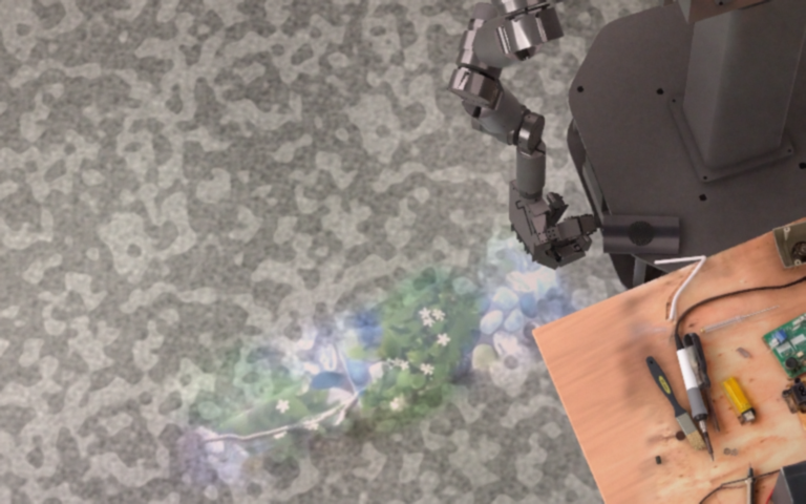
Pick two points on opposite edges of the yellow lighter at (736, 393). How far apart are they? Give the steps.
Actual size ≈ 7.7 cm
Opposite edges: (728, 379), (752, 420)
Size in the image = √((752 − 728)² + (420 − 379)²) = 48 px
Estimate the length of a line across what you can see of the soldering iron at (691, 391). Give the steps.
Actual size ≈ 20.7 cm
Opposite edges: (673, 335), (713, 455)
Size in the image = √((713 − 673)² + (455 − 335)²) = 126 px
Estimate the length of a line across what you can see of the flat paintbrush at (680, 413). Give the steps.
Actual size ≈ 17.0 cm
Opposite edges: (647, 357), (701, 449)
Size in the image = √((701 − 647)² + (449 − 357)²) = 107 px
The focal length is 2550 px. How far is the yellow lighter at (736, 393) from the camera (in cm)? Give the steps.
Distance = focal length × actual size / size in the image = 2550 × 7.7 / 48 = 409.1 cm
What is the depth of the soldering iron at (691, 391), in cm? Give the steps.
Distance = focal length × actual size / size in the image = 2550 × 20.7 / 126 = 418.9 cm
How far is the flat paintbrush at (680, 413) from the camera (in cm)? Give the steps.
Distance = focal length × actual size / size in the image = 2550 × 17.0 / 107 = 405.1 cm
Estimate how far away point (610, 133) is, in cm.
456.8
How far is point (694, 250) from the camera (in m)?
4.479
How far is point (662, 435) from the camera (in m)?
4.002
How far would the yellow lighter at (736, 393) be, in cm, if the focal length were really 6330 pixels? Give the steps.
Distance = focal length × actual size / size in the image = 6330 × 7.7 / 48 = 1015.4 cm
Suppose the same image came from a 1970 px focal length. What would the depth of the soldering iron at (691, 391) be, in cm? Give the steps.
Distance = focal length × actual size / size in the image = 1970 × 20.7 / 126 = 323.6 cm
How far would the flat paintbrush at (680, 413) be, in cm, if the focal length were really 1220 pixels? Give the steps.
Distance = focal length × actual size / size in the image = 1220 × 17.0 / 107 = 193.8 cm
